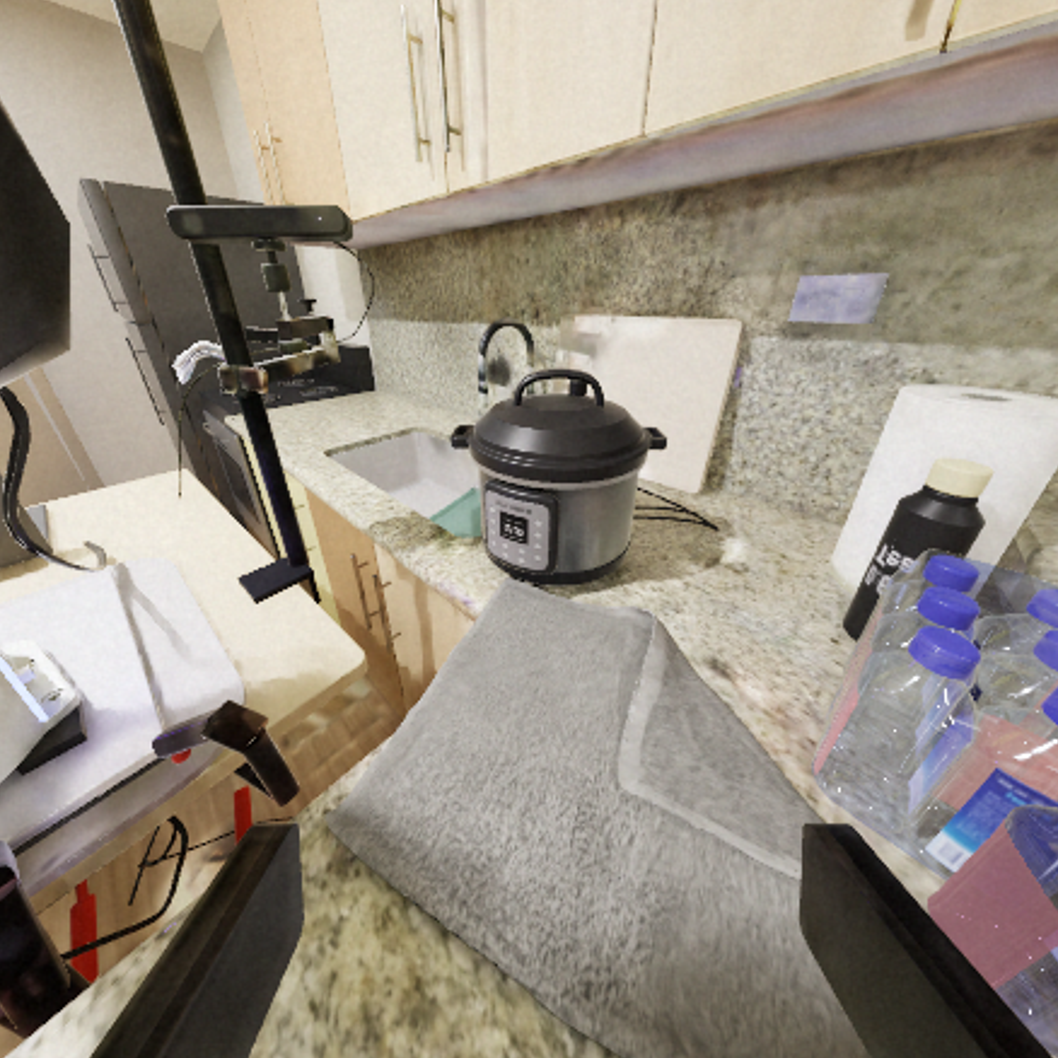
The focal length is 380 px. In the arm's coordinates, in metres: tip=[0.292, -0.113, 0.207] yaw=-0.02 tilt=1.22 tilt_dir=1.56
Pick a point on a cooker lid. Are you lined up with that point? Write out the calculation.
Cooker lid: at (525, 431)
Where the gripper would land if it went straight down: below the image
Error right in the image ≈ 0.003 m
Error up in the image ≈ 0.432 m
Image right, in the arm's axes = (cos(yaw), sin(yaw)) = (cos(-0.02), sin(-0.02)) = (1.000, -0.020)
Image up, in the arm's axes = (-sin(yaw), cos(yaw)) = (0.020, 1.000)
Move = error right × image right + error up × image up = 0.003 × (1.000, -0.020) + 0.432 × (0.020, 1.000) = (0.012, 0.432) m
Goal = tip + move = (0.292, -0.113) + (0.012, 0.432) = (0.304, 0.319) m
Distance to move = √(0.012² + 0.432²) = 0.432 m
Lined up (within 0.02 m)? 0.432 ≥ 0.02, so no
